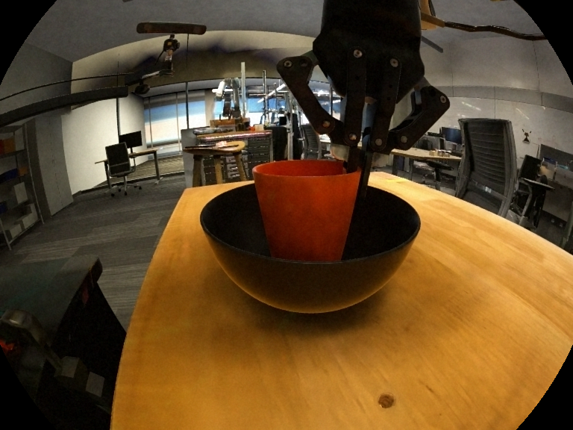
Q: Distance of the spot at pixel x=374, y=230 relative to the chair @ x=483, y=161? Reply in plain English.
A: The distance is about 133.6 cm.
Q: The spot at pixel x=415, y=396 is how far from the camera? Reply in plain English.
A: The camera is 7.4 cm from the spot at pixel x=415, y=396.
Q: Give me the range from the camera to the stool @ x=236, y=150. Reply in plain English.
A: I'd estimate 103.1 cm.
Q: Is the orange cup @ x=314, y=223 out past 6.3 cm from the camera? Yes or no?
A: Yes.
